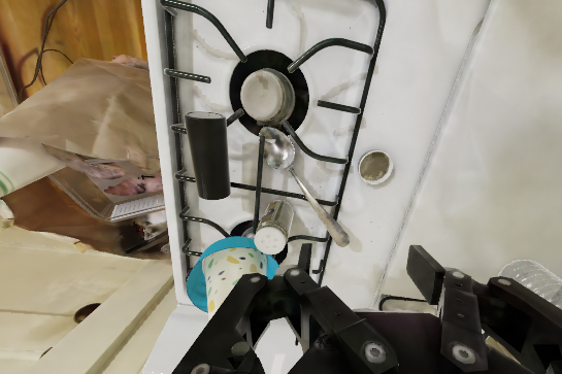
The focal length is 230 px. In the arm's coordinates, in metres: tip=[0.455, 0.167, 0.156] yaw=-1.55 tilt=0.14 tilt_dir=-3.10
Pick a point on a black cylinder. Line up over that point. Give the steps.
Black cylinder: pixel (211, 128)
Going straight down, the gripper lands at: (338, 180)
Offset right in the image: about -0.136 m
Offset up in the image: about 0.075 m
Image right, in the arm's axes = (cos(yaw), sin(yaw)) = (cos(-1.55), sin(-1.55)) = (0.021, -1.000)
Image up, in the arm's axes = (-sin(yaw), cos(yaw)) = (1.000, 0.021)
Move = offset right * image right + offset up * image up = -0.136 * (0.021, -1.000) + 0.075 * (1.000, 0.021) = (0.072, 0.138) m
New position = tip + move = (0.455, 0.167) + (0.072, 0.138) = (0.527, 0.305) m
Distance to move = sqrt(0.072^2 + 0.138^2) = 0.156 m
Lined up before the move (within 0.02 m)? 0.156 >= 0.02, so no
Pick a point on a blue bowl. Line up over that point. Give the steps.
Blue bowl: pixel (197, 296)
Going straight down, the gripper lands at: (338, 180)
Offset right in the image: about -0.191 m
Offset up in the image: about -0.137 m
Image right, in the arm's axes = (cos(yaw), sin(yaw)) = (cos(-1.55), sin(-1.55)) = (0.021, -1.000)
Image up, in the arm's axes = (-sin(yaw), cos(yaw)) = (1.000, 0.021)
Move = offset right * image right + offset up * image up = -0.191 * (0.021, -1.000) + (-0.137) * (1.000, 0.021) = (-0.141, 0.188) m
New position = tip + move = (0.455, 0.167) + (-0.141, 0.188) = (0.314, 0.355) m
Distance to move = sqrt((-0.141)^2 + 0.188^2) = 0.235 m
Lined up before the move (within 0.02 m)? 0.235 >= 0.02, so no
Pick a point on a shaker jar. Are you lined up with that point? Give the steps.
Shaker jar: pixel (282, 217)
Going straight down, the gripper lands at: (338, 180)
Offset right in the image: about -0.077 m
Offset up in the image: about -0.038 m
Image right, in the arm's axes = (cos(yaw), sin(yaw)) = (cos(-1.55), sin(-1.55)) = (0.021, -1.000)
Image up, in the arm's axes = (-sin(yaw), cos(yaw)) = (1.000, 0.021)
Move = offset right * image right + offset up * image up = -0.077 * (0.021, -1.000) + (-0.038) * (1.000, 0.021) = (-0.040, 0.076) m
New position = tip + move = (0.455, 0.167) + (-0.040, 0.076) = (0.415, 0.243) m
Distance to move = sqrt((-0.040)^2 + 0.076^2) = 0.086 m
Lined up (within 0.02 m)? 0.086 >= 0.02, so no
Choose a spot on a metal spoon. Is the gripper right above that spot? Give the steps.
Metal spoon: pixel (278, 151)
Going straight down, the gripper lands at: (338, 180)
Offset right in the image: about -0.083 m
Offset up in the image: about 0.039 m
Image right, in the arm's axes = (cos(yaw), sin(yaw)) = (cos(-1.55), sin(-1.55)) = (0.021, -1.000)
Image up, in the arm's axes = (-sin(yaw), cos(yaw)) = (1.000, 0.021)
Move = offset right * image right + offset up * image up = -0.083 * (0.021, -1.000) + 0.039 * (1.000, 0.021) = (0.037, 0.084) m
New position = tip + move = (0.455, 0.167) + (0.037, 0.084) = (0.492, 0.251) m
Distance to move = sqrt(0.037^2 + 0.084^2) = 0.092 m
Lined up (within 0.02 m)? 0.092 >= 0.02, so no
